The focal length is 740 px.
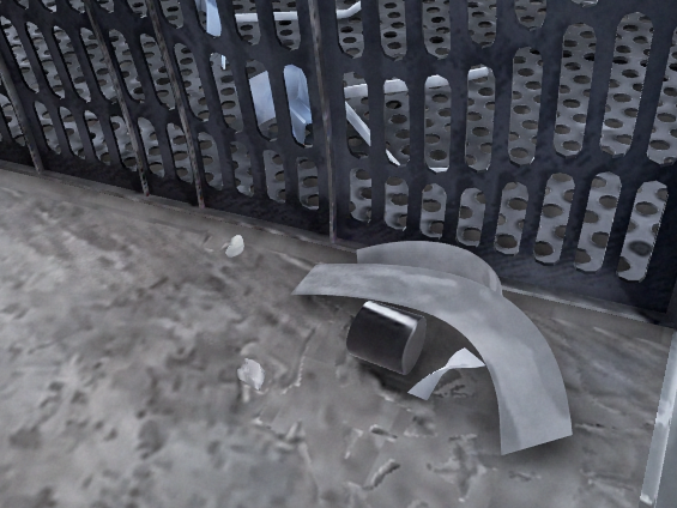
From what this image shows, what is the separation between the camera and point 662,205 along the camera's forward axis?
31.7cm

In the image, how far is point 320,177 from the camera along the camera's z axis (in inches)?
12.02

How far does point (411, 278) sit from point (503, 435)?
0.065 meters

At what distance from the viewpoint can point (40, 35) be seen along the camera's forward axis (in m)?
0.493

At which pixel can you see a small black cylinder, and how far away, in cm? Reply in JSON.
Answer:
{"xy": [403, 343], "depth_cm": 25.2}

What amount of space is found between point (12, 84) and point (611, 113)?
0.954ft

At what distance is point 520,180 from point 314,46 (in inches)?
3.42

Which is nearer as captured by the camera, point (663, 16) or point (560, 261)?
point (663, 16)

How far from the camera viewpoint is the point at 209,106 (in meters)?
0.305

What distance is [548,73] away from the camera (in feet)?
0.771

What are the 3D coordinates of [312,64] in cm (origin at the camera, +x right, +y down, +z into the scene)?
(-1.0, -6.9, 26.9)

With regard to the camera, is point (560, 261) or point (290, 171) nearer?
point (560, 261)

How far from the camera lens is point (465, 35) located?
0.238 m

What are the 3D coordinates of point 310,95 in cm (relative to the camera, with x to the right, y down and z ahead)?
(-1.0, -6.0, 27.9)

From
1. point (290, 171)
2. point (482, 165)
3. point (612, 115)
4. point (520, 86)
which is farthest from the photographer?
point (520, 86)

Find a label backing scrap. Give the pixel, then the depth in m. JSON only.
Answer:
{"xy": [523, 425], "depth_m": 0.236}

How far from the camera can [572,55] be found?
418 millimetres

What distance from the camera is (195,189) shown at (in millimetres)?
342

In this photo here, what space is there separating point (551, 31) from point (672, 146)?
0.152 metres
